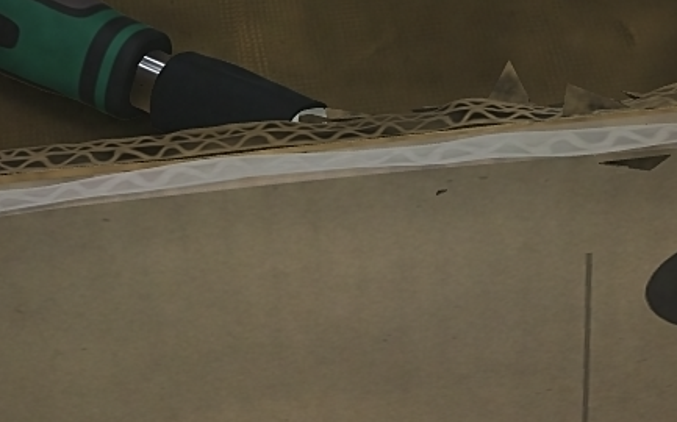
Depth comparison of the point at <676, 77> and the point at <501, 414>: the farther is the point at <676, 77>.
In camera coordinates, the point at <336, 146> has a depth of 54.2 centimetres.
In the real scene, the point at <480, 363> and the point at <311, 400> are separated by 3.1 centimetres, point to point.
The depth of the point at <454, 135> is 54.2 centimetres.
